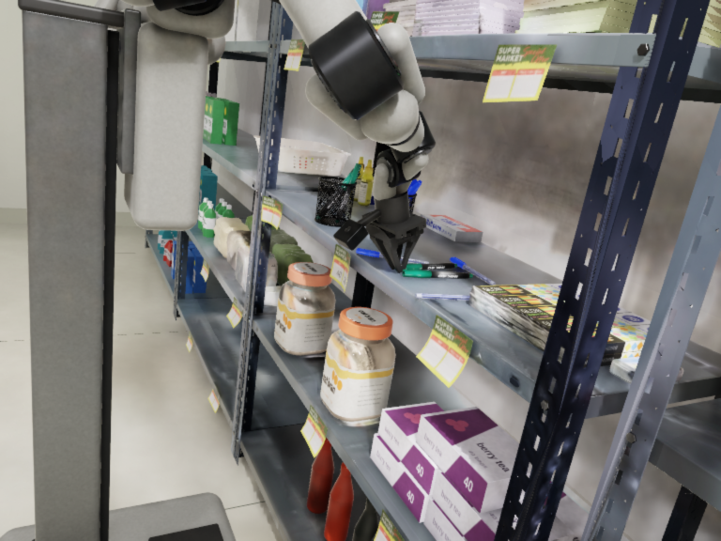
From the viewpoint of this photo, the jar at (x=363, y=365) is 118.4 centimetres away.
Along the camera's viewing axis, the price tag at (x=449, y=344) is 82.1 centimetres out.
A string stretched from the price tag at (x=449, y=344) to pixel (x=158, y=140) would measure 50.0 centimetres.
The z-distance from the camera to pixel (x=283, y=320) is 148.0 centimetres.
